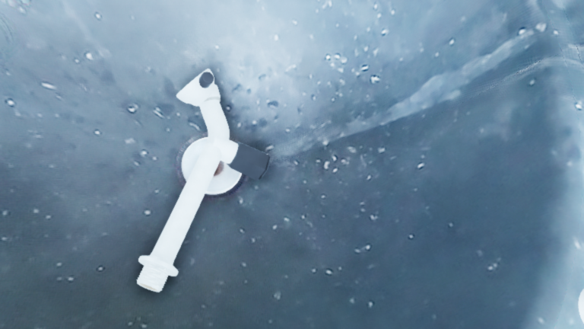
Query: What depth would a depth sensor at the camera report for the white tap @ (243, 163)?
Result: Roughly 0.391 m.
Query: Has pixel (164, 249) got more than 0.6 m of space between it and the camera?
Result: No.
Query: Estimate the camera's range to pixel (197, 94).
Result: That's 0.383 m.
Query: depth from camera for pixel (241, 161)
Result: About 0.390 m from the camera.
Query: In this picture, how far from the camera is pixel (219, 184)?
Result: Roughly 0.413 m.
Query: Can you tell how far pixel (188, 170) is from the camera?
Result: 0.411 m.
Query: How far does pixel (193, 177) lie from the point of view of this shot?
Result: Around 0.365 m.
